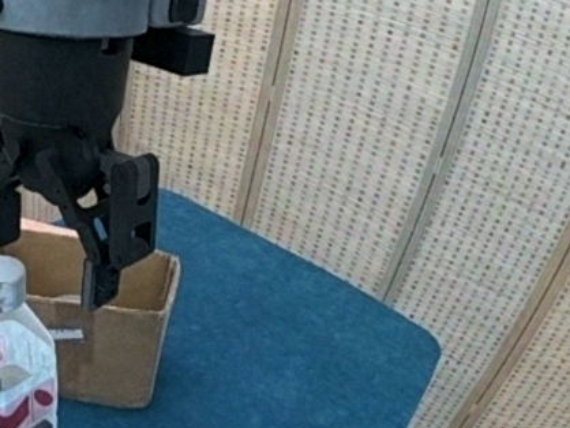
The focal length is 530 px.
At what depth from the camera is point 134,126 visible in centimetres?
166.7

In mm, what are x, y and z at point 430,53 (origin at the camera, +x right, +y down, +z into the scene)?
(350, -375, 1197)

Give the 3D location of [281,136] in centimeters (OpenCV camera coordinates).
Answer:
(-0.6, -21.6, 149.7)

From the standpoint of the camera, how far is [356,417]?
68.2cm

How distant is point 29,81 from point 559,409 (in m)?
1.602

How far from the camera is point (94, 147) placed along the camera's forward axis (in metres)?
0.259

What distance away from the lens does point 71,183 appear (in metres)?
0.269

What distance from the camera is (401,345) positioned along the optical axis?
0.860 m

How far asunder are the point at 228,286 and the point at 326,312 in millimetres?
171

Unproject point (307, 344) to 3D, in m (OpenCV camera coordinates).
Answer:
(0.037, 0.195, 0.795)

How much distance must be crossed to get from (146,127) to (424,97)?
0.875 meters

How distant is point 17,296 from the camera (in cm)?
27.7

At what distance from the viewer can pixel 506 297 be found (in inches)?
50.92

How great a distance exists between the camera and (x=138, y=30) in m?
0.247

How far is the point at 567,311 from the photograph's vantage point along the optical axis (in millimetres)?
1239

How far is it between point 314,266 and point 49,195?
0.762 metres
